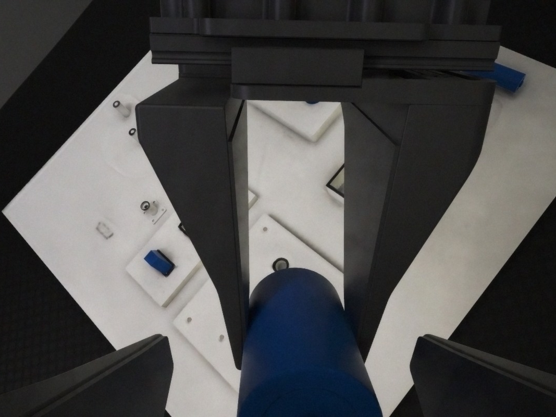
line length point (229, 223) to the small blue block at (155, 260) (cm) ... 24.1
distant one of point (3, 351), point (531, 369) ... point (3, 351)
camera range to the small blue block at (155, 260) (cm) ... 33.1
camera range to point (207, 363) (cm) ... 32.0
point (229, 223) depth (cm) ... 10.8
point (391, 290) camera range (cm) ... 11.7
